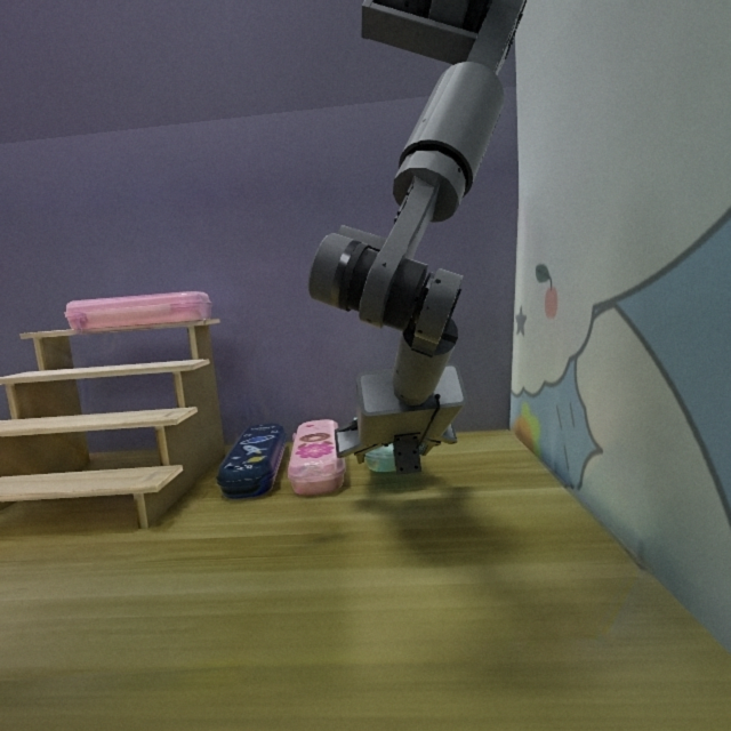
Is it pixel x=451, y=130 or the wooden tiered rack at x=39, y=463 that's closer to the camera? That's pixel x=451, y=130.
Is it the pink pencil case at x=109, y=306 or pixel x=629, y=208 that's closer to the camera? That's pixel x=629, y=208.
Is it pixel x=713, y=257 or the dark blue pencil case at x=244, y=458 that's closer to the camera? That's pixel x=713, y=257.
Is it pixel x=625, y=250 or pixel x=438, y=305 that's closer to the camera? That's pixel x=438, y=305.
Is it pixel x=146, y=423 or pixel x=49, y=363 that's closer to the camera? That's pixel x=146, y=423.
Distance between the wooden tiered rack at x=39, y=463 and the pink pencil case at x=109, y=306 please Roughly 258 millimetres in a straight line.
